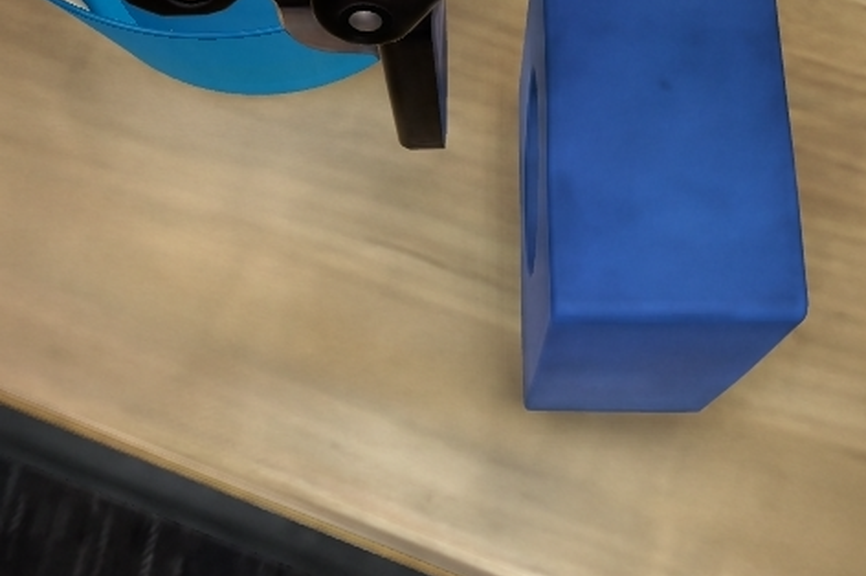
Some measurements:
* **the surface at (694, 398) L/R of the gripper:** right
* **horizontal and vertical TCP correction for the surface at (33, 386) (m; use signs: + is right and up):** -0.123, -0.033
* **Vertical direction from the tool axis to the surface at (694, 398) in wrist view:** down
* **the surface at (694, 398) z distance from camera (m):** 0.198
